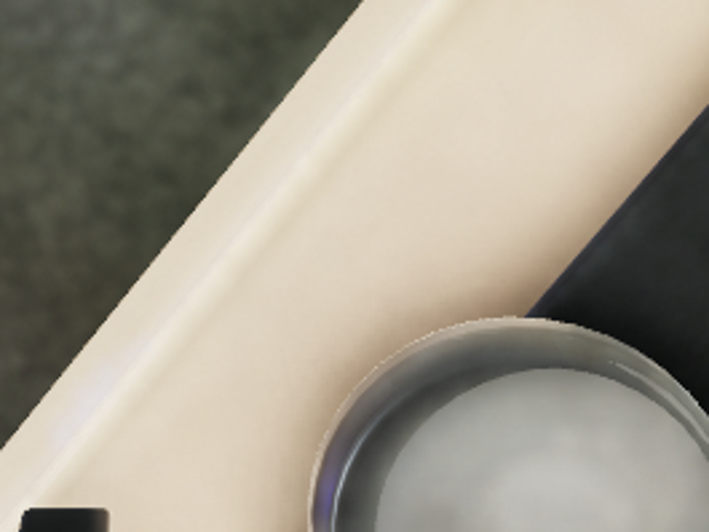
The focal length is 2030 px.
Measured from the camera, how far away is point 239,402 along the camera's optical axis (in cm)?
18.6

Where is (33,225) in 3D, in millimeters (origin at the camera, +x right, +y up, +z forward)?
(-152, 19, 955)

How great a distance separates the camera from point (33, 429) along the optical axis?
204mm

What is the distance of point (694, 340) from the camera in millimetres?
184

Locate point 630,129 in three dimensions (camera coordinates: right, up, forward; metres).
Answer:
(0.024, 0.012, 0.182)

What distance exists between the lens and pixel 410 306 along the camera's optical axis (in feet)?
0.607

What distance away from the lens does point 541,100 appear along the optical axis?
180mm

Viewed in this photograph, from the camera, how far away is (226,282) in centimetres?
18.3

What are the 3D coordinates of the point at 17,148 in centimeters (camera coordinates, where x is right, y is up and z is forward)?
(-15.8, 5.5, 94.3)

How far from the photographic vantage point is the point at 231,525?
7.48 inches

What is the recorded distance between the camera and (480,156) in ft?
0.595

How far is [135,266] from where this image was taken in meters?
0.966
